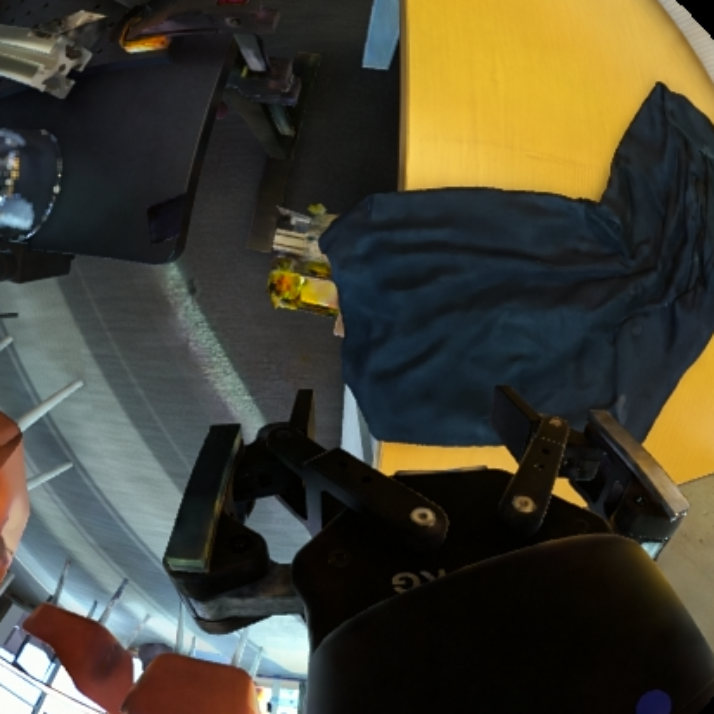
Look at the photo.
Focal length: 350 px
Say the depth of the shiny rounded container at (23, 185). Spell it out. one hundred thirty-three millimetres
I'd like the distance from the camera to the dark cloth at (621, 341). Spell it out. two hundred sixty-three millimetres
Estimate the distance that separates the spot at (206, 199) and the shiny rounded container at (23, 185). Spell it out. eight hundred twenty-five millimetres
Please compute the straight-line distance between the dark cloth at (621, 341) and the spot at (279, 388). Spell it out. nine hundred twenty-one millimetres
